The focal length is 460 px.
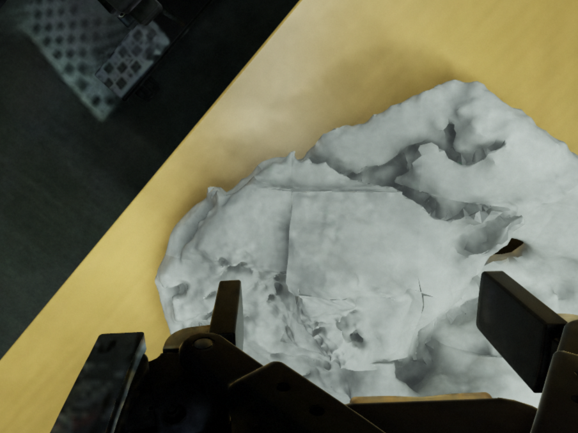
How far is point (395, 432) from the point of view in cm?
8.7

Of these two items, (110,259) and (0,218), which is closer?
(110,259)

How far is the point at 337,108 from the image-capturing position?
0.239 meters

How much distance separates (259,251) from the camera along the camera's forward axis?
0.208 m

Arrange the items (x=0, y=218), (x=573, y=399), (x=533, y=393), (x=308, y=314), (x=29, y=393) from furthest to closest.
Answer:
(x=0, y=218)
(x=29, y=393)
(x=533, y=393)
(x=308, y=314)
(x=573, y=399)

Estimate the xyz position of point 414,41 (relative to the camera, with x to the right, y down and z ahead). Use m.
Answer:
(0.062, -0.087, 0.232)

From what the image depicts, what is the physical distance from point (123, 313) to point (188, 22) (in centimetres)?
70.0

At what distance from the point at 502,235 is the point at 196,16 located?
2.533 ft

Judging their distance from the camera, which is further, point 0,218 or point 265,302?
point 0,218

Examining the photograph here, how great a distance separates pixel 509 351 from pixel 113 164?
0.964 meters

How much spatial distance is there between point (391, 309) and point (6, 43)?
1011 millimetres

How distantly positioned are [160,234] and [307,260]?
3.87 inches

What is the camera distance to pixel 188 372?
0.108 m

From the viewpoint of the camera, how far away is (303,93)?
23.6 cm

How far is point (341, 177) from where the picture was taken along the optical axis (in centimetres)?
21.3

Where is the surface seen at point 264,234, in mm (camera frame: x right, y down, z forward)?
(-11, 8, 208)

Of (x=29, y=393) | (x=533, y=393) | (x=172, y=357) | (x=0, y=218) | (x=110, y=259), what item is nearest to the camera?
(x=172, y=357)

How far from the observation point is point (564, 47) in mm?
236

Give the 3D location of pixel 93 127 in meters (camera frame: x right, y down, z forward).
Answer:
(-0.408, -0.187, 0.963)

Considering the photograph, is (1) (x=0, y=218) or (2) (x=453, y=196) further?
(1) (x=0, y=218)

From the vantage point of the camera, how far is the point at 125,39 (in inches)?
32.77

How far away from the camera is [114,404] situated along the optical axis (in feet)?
0.285

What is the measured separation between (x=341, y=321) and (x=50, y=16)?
961 millimetres
